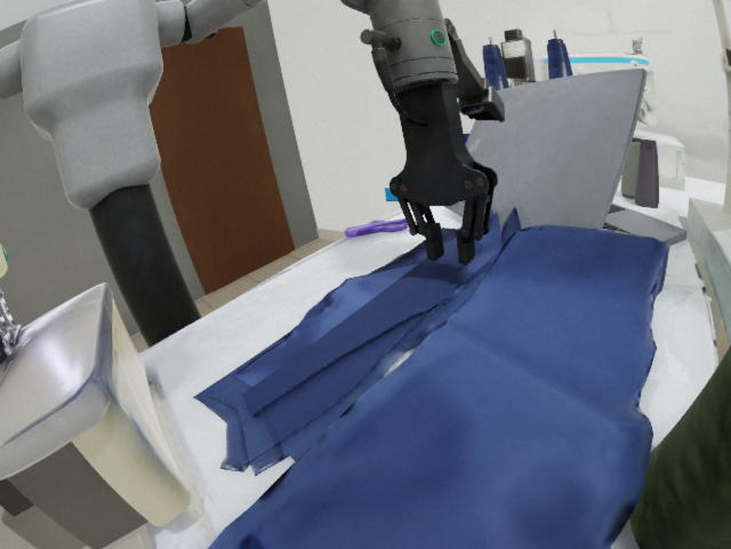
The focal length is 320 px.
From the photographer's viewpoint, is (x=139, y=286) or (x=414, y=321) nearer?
(x=414, y=321)

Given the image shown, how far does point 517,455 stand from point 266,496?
4.25 inches

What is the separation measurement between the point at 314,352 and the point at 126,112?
48.2cm

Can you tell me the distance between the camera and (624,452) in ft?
0.27

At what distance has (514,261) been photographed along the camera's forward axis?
9.77 inches

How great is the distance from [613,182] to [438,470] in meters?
0.26

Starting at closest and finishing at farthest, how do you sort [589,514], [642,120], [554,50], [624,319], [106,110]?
[589,514] → [624,319] → [106,110] → [554,50] → [642,120]

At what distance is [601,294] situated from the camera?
19.0 cm

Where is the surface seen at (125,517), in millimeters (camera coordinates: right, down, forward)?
(-116, 117, 90)

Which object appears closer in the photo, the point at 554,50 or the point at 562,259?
the point at 562,259

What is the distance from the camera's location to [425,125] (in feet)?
0.71

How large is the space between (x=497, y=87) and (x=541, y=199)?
369 mm

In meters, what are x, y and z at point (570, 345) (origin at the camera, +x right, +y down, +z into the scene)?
(0.127, 0.044, 0.167)

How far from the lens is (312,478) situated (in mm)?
119

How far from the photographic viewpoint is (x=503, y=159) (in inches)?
14.86

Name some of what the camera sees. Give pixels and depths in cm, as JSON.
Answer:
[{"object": "purple thread snips", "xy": [379, 228], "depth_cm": 49.0}]

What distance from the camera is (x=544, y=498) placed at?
0.266ft

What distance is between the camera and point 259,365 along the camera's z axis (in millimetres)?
238
